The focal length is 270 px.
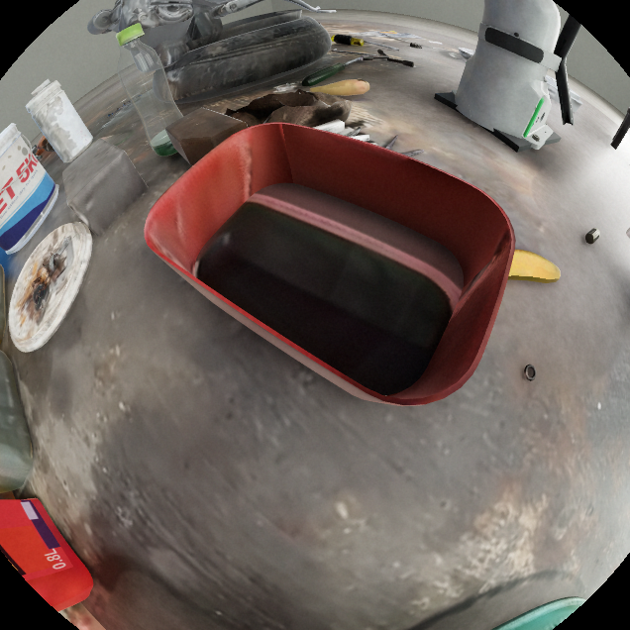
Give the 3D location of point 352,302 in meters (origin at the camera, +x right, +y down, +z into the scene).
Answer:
(0.021, -0.007, 0.154)

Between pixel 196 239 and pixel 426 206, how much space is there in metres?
0.155

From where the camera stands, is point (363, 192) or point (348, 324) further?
point (363, 192)

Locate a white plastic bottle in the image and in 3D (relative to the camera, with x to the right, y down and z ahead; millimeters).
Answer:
[75, 135], at (-554, -416, 350)

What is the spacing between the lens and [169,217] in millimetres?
146

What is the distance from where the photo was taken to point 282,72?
34.7cm

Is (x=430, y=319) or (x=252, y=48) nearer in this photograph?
(x=430, y=319)

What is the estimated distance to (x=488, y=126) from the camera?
268 mm

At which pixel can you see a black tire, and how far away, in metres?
(271, 52), 0.298 metres

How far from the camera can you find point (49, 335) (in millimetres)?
193

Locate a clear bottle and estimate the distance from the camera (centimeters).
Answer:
(147,77), 18.0 centimeters

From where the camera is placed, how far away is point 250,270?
0.168 meters

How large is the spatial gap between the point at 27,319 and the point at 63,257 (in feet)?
0.313

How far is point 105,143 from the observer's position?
9.21 inches

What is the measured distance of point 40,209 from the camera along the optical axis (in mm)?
279

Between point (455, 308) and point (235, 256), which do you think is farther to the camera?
point (235, 256)

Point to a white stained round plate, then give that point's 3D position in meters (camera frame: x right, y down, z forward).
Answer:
[47, 303], at (-0.317, -0.013, 0.209)

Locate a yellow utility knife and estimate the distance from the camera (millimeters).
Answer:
(534, 265), 178 millimeters

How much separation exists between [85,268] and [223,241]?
19.5 cm

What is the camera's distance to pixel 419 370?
5.34 inches

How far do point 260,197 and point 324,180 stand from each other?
0.052 meters

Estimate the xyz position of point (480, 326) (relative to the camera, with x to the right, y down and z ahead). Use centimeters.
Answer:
(6.9, 0.5, 9.8)

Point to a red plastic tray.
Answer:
[360, 238]
